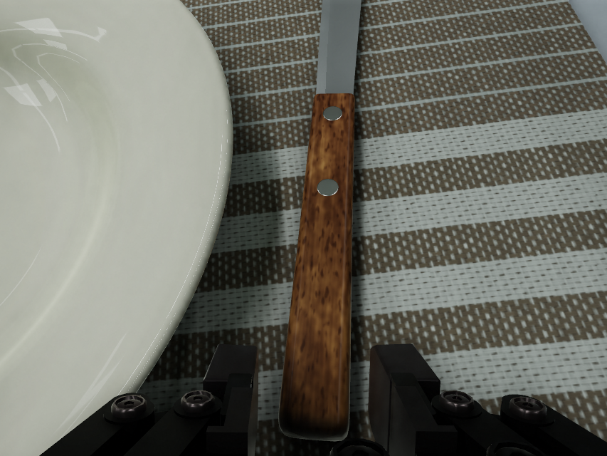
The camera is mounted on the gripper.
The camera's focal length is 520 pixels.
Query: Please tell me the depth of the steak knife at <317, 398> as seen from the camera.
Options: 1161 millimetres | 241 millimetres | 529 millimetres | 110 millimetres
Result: 110 millimetres
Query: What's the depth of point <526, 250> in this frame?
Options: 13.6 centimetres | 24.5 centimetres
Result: 13.6 centimetres
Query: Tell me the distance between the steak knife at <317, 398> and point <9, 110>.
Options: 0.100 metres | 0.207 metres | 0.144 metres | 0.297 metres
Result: 0.144 metres
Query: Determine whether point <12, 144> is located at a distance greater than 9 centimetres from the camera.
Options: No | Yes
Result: Yes
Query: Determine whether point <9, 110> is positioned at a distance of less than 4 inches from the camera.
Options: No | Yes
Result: No
